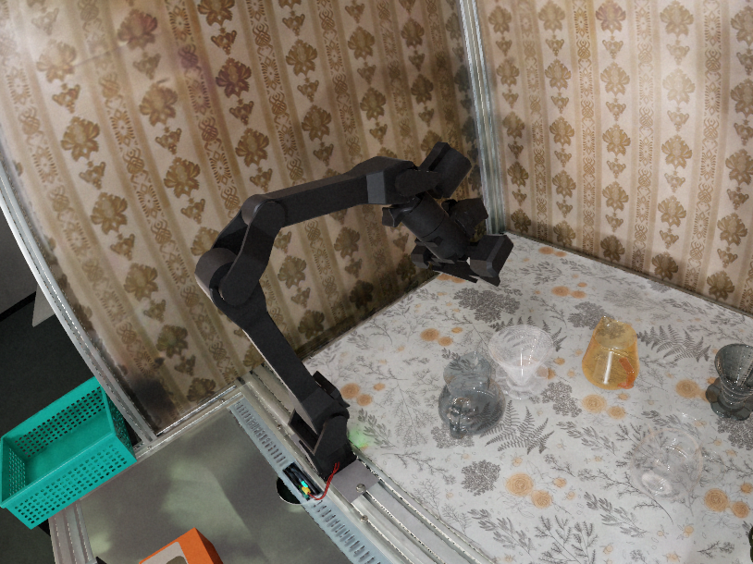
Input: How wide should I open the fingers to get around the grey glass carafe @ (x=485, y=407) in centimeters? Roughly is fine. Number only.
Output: 10
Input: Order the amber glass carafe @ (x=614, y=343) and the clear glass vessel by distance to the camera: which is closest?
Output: clear glass vessel
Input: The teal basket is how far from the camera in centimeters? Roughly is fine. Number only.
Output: 65
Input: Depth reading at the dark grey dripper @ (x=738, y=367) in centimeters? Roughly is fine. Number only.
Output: 61
